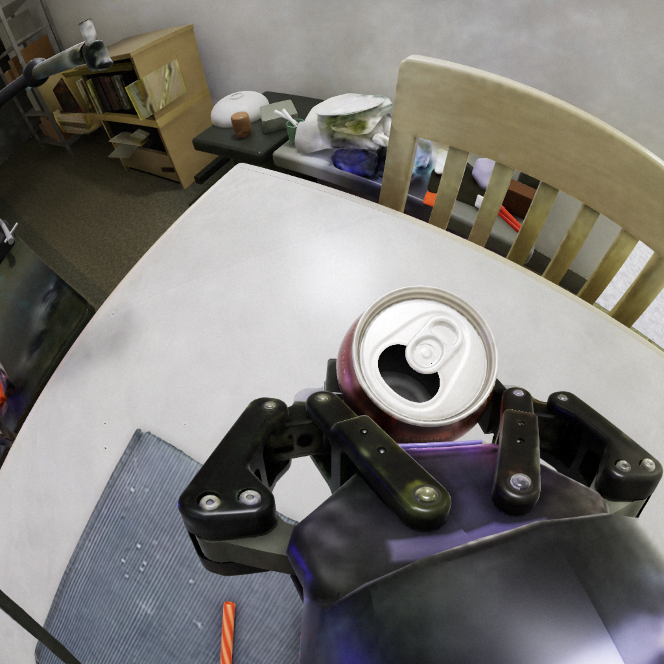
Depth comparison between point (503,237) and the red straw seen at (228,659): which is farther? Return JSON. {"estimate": "point (503,237)"}
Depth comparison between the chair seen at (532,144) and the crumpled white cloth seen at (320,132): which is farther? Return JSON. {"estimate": "crumpled white cloth"}
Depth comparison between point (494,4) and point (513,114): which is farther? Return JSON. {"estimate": "point (494,4)"}
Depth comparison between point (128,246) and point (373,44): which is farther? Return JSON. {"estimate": "point (128,246)"}
